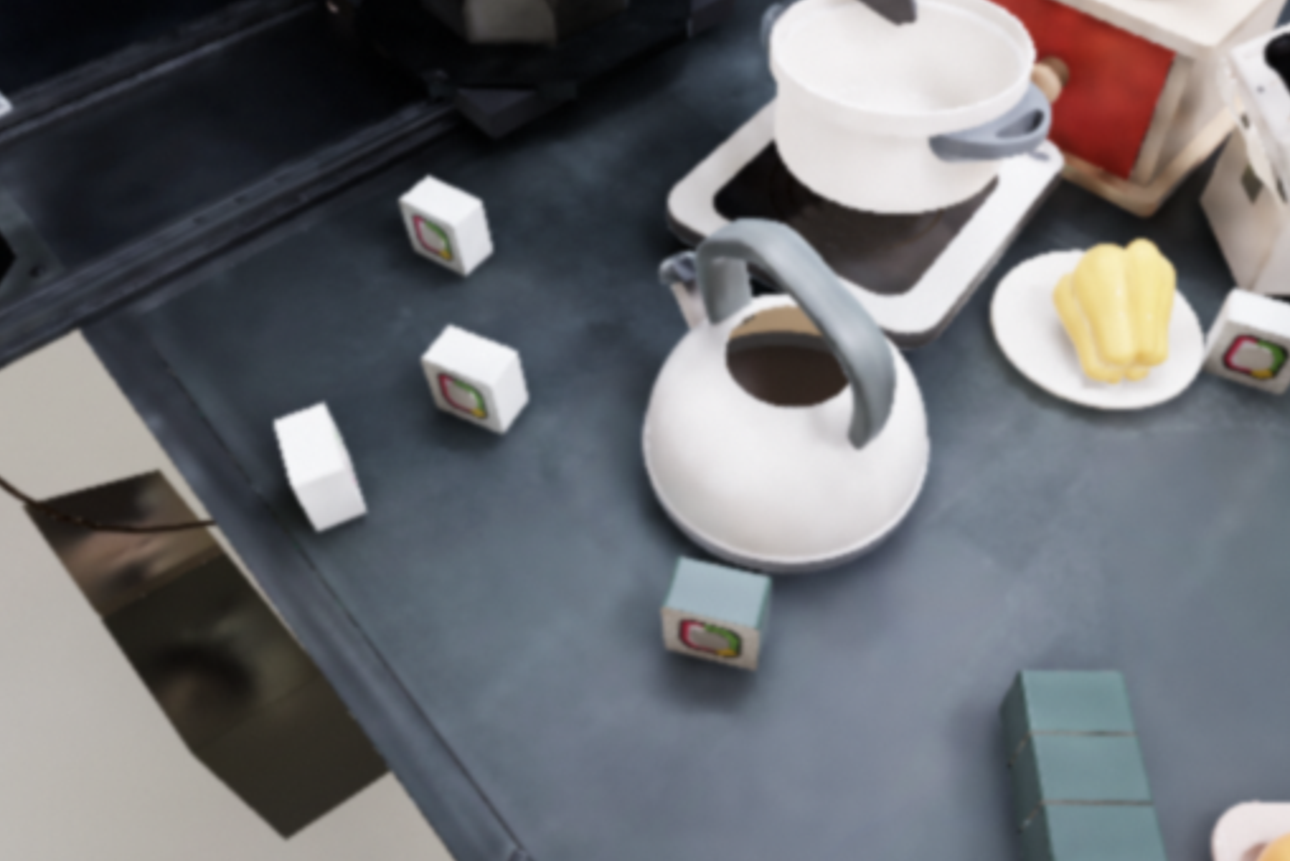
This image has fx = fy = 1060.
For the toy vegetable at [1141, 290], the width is 5.0 cm.
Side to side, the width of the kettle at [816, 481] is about 11.1 cm.
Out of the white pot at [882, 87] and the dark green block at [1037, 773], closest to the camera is the dark green block.
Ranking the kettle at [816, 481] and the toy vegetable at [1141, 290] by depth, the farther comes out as the toy vegetable.
